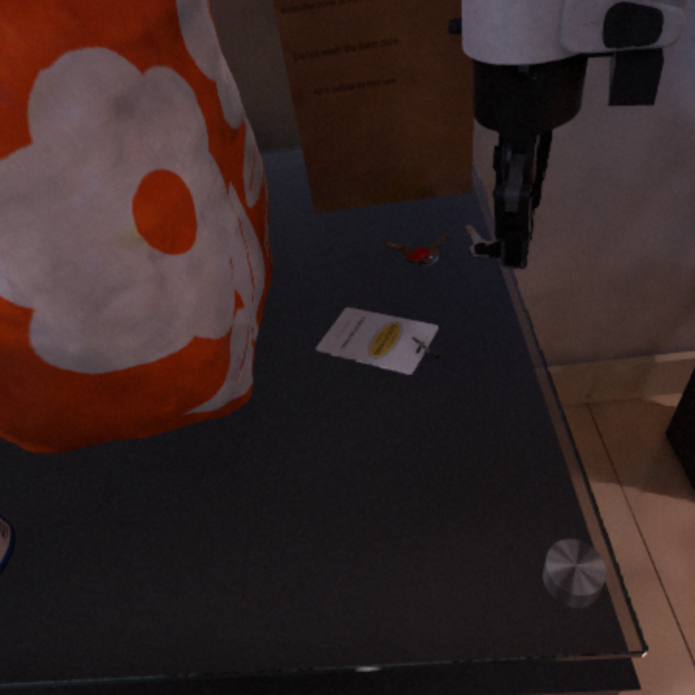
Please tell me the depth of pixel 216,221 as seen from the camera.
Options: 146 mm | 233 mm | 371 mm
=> 371 mm
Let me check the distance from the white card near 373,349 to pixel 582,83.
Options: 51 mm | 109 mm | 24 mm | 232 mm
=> 232 mm
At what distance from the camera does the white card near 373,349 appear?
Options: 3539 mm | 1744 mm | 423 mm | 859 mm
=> 423 mm
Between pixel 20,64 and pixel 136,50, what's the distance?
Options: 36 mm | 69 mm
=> 69 mm
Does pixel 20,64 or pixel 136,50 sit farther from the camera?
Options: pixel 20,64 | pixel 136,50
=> pixel 136,50
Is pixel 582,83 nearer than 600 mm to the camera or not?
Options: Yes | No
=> Yes
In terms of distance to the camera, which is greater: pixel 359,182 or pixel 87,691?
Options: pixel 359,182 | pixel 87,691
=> pixel 359,182
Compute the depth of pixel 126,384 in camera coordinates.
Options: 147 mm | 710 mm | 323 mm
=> 323 mm
